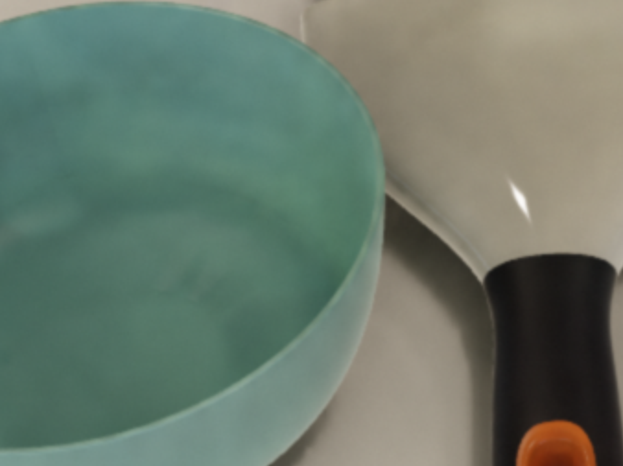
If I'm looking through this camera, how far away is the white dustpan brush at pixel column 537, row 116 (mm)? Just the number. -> 948
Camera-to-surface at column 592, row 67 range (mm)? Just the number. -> 960
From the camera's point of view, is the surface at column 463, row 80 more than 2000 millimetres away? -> nope
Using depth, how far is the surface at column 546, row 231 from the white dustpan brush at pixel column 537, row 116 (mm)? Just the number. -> 44
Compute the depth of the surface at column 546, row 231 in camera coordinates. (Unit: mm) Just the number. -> 917
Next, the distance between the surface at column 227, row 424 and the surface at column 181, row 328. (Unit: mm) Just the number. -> 104
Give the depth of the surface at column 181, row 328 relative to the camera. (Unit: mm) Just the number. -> 957
